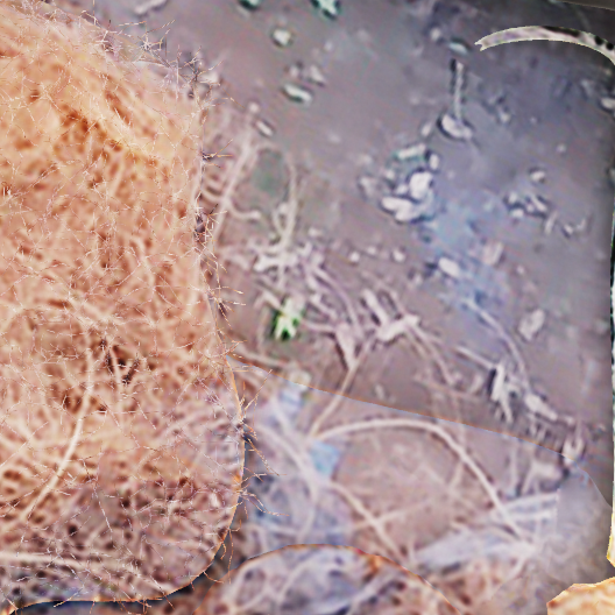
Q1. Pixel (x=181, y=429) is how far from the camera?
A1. 48 centimeters.

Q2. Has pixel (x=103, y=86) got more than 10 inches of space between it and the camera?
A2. Yes.

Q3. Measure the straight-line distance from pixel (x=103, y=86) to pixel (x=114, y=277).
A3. 7 centimeters.

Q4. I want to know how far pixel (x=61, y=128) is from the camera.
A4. 48 centimeters.

